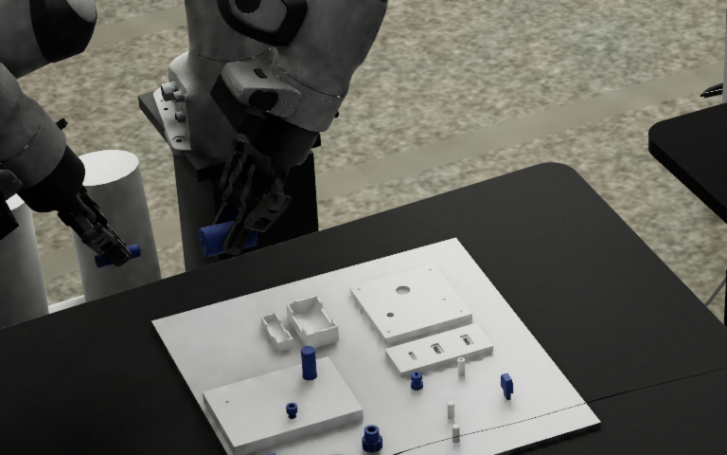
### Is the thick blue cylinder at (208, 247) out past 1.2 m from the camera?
Yes

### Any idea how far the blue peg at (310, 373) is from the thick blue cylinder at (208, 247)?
0.18 m

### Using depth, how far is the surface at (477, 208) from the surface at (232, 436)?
0.53 m

